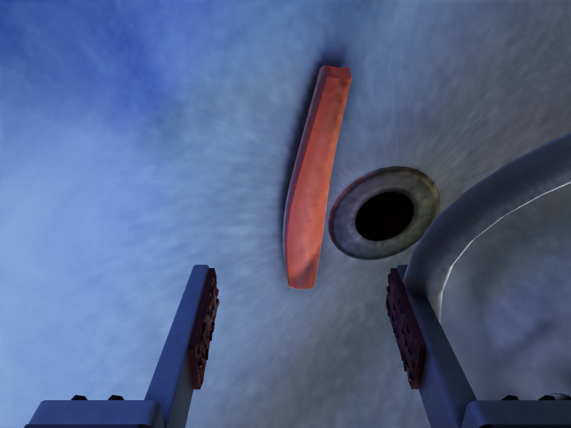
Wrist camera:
<question>How far is the orange handle near (323, 118) located from the surface at (293, 73), in mm?</question>
<answer>A straight line from the orange handle near (323, 118) to the surface at (293, 73) would be 23 millimetres long.</answer>
<question>Now find how far the surface at (293, 272) is from the surface at (546, 227). I need it in mm.</question>
<answer>The segment joining the surface at (546, 227) and the surface at (293, 272) has a length of 133 millimetres.</answer>
<question>Estimate the camera's range to the orange handle near (323, 118). I need it in mm.</question>
<answer>The z-distance from the camera to the orange handle near (323, 118) is 198 millimetres.</answer>
